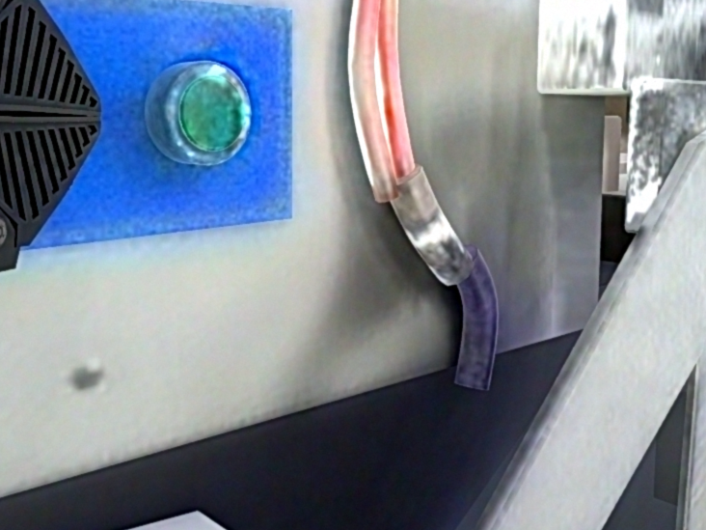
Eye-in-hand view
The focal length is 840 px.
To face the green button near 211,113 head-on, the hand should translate 2.9 cm right and 0.1 cm up.
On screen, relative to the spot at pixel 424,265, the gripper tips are higher.
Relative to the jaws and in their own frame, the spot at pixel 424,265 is 9.1 cm right, 5.6 cm down and 13.1 cm forward.
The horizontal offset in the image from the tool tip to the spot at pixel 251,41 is 3.5 cm right.
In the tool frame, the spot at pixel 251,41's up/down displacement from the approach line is 2.4 cm up.
